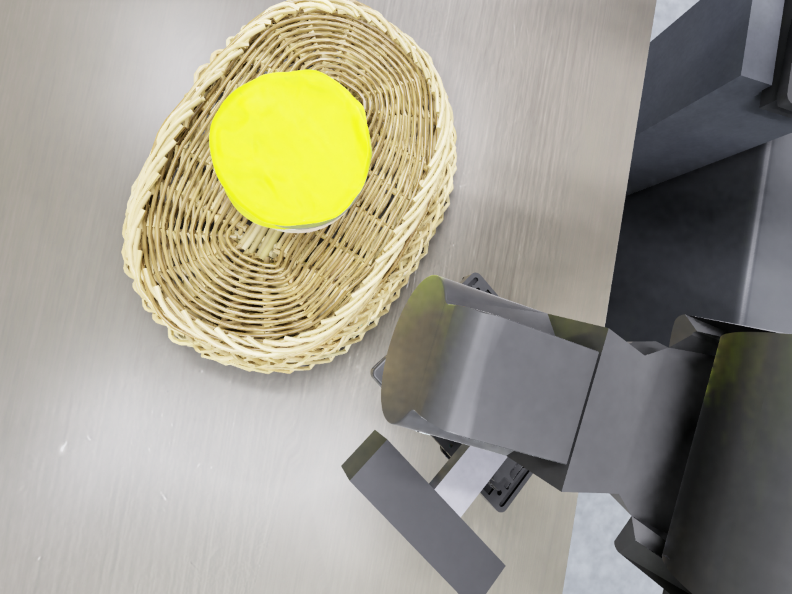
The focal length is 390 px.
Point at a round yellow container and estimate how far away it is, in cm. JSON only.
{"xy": [319, 142], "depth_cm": 22.8}
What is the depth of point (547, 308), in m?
0.37
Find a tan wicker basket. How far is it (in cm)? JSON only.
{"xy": [237, 327], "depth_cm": 25.8}
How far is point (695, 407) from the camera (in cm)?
12.7
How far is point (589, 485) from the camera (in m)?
0.12
